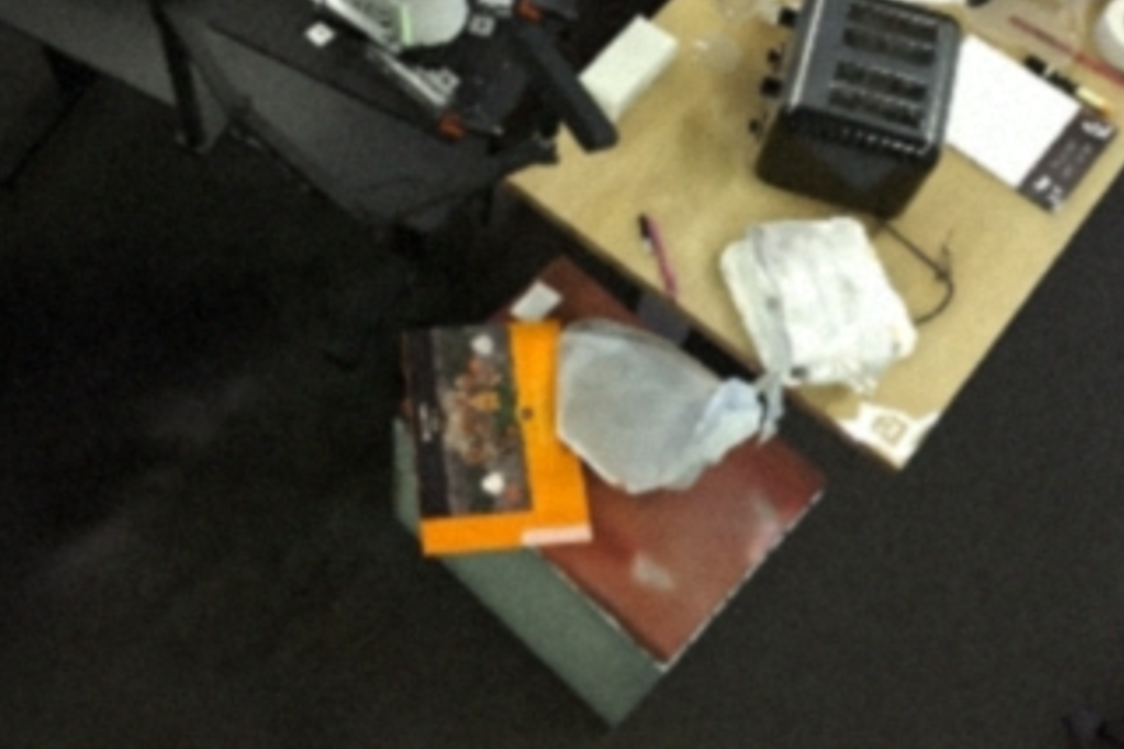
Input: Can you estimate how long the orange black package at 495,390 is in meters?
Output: 0.35 m
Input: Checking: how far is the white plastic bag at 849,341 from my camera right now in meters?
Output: 1.88 m
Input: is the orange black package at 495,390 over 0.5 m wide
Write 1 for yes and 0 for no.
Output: 0
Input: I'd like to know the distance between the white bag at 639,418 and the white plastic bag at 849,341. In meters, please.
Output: 0.32 m
